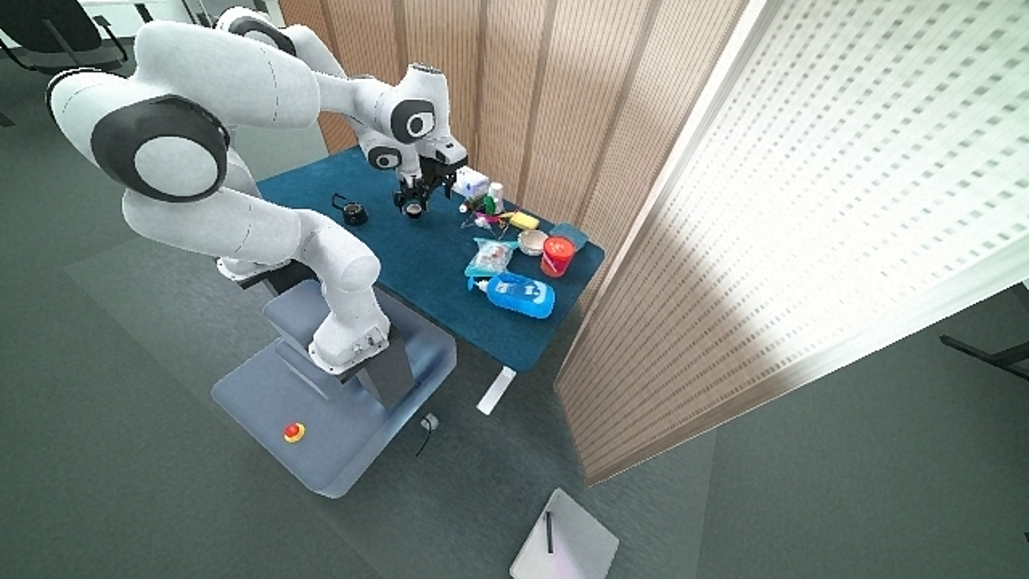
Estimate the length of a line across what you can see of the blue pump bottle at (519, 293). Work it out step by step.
Physical size ~ 23.2 cm
Opposite edges: (487, 283), (552, 304)
Size in the image = sqrt((552 - 487)**2 + (304 - 283)**2) = 68 px
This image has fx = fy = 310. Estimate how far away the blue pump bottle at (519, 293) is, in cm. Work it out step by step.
Distance = focal length * physical size / size in the image = 310 * 23.2 / 68 = 105.8 cm
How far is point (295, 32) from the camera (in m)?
0.753
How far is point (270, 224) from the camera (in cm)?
51.4
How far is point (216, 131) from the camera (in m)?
0.376
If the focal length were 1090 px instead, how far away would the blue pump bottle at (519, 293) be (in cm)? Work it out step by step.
Distance = focal length * physical size / size in the image = 1090 * 23.2 / 68 = 371.9 cm
